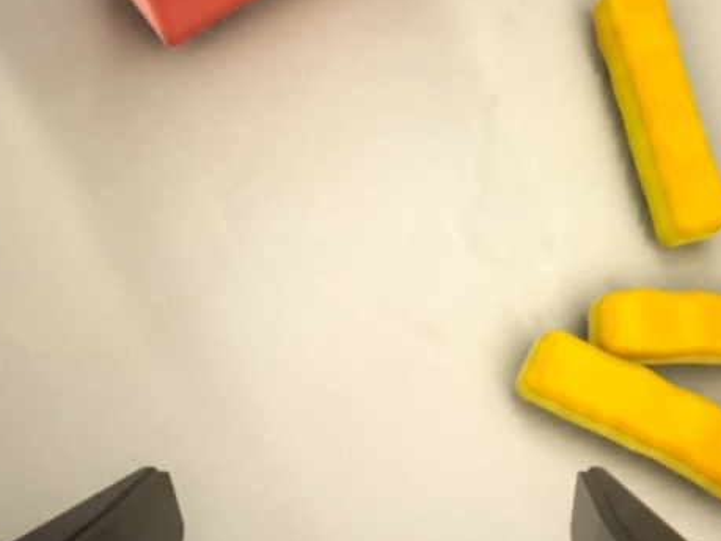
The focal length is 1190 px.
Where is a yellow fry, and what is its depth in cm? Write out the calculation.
Location: (657, 93)
Edge pixels: (623, 120), (692, 100)
Apparent size = sqrt((692 - 623)**2 + (120 - 100)**2) = 72 px
Physical size ~ 1.4 cm
Depth = focal length * physical size / apparent size = 1190 * 1.4 / 72 = 23.1 cm
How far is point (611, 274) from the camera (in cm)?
22.7
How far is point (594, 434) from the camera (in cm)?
22.0
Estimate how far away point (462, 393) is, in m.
0.218
